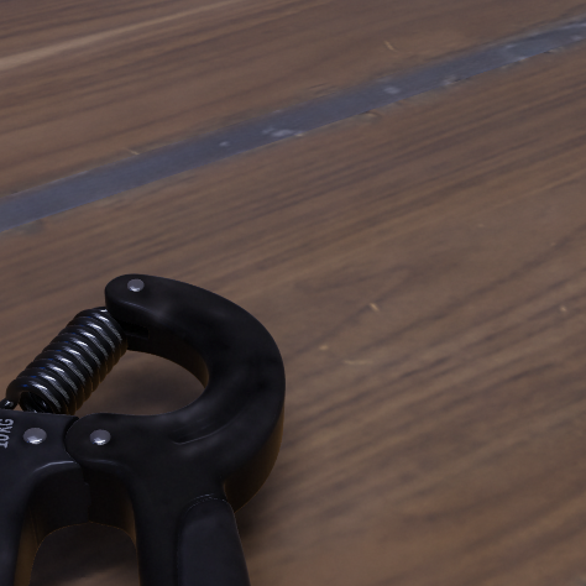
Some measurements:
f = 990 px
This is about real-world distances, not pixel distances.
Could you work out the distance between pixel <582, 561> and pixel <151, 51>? 26.4 cm
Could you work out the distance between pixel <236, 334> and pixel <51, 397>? 4.2 cm
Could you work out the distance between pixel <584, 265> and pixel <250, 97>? 14.0 cm
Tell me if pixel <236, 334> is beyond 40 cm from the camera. Nope
